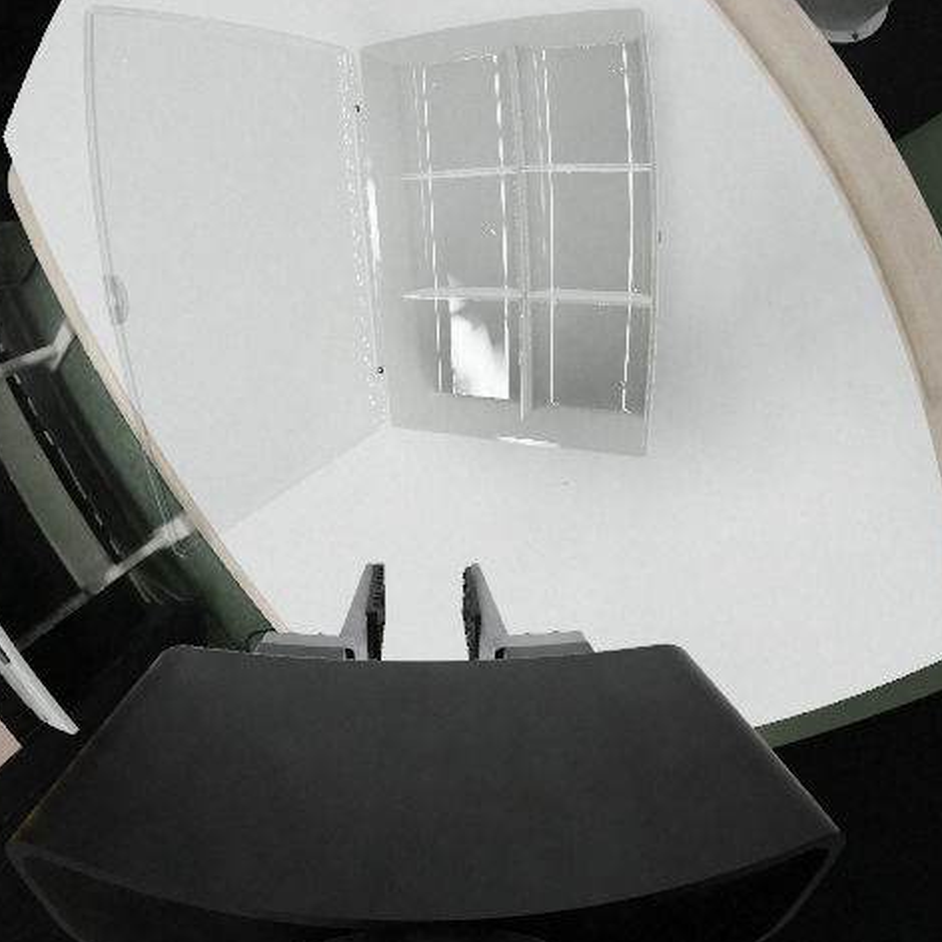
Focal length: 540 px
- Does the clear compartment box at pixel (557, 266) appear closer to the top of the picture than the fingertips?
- Yes
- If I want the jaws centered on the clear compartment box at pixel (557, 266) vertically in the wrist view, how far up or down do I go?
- 5.2 inches up
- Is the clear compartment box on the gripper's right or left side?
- Right
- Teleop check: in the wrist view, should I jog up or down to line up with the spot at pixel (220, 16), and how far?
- 12.1 inches up
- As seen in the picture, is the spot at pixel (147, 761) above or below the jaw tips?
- Below
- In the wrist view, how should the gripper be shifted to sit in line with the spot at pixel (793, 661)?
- 9.3 inches right, 3.8 inches down
